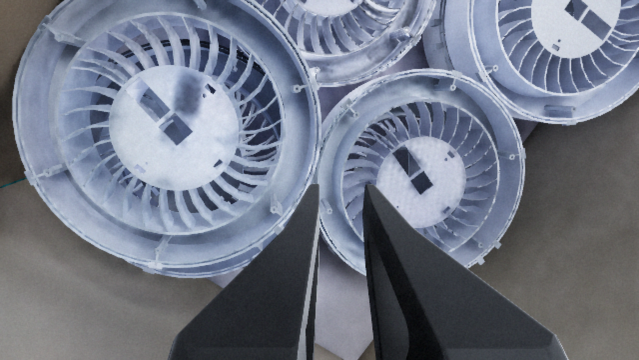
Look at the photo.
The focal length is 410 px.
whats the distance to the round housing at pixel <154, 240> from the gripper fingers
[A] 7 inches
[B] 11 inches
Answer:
A
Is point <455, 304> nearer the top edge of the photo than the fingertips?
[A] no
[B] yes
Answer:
A
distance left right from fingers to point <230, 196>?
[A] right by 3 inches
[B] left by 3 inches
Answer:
B
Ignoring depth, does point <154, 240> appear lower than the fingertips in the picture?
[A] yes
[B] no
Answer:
A
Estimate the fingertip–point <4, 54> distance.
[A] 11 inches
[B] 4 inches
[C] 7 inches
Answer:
C
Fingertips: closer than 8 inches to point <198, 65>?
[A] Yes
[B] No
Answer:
A
